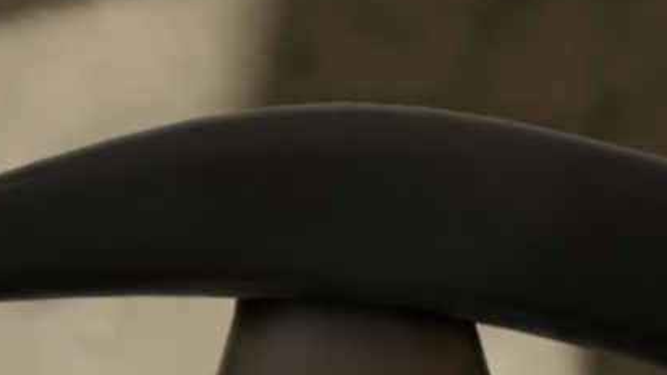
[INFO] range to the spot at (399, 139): 9.8 centimetres
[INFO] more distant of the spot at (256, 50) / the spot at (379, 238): the spot at (256, 50)
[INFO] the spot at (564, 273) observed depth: 9.8 centimetres
